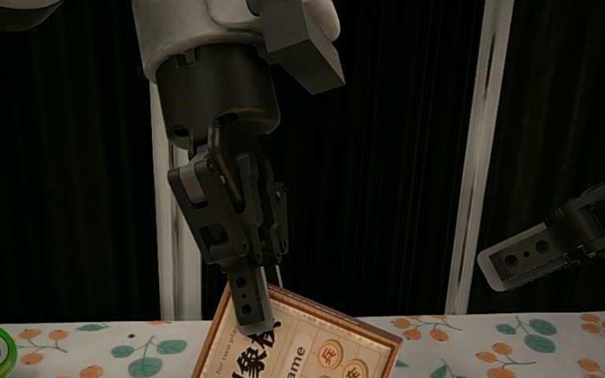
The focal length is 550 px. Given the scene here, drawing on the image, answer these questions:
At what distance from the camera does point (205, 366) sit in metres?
0.334

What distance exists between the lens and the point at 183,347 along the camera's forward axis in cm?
58.1

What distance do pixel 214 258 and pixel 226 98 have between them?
9.4cm

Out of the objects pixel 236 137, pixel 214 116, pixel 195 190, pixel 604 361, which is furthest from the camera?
pixel 604 361

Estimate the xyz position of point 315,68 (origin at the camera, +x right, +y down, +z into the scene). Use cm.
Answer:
(0.8, -7.5, 34.4)

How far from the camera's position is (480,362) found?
1.919ft

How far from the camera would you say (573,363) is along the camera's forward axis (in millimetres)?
594

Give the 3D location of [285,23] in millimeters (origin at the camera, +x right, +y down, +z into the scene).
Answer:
(-9, -92, 305)

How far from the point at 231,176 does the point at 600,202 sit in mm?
194

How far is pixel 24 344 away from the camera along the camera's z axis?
572 millimetres

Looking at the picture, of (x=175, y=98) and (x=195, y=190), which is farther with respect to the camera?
(x=175, y=98)

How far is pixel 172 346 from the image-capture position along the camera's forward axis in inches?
22.89

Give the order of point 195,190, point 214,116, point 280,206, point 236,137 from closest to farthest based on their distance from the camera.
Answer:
point 195,190 → point 214,116 → point 236,137 → point 280,206

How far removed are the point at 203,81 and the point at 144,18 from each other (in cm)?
6.0

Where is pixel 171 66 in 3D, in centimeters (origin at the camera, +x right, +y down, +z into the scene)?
(-8.0, -7.5, 33.5)

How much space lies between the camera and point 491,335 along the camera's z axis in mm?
637

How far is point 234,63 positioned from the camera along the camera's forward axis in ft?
1.088

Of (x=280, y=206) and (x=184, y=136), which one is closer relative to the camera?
(x=184, y=136)

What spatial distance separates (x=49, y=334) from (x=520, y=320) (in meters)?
0.545

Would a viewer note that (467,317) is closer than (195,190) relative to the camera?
No

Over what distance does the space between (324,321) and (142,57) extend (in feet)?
0.653

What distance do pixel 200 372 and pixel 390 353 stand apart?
117mm

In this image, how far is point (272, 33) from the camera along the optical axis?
306 millimetres
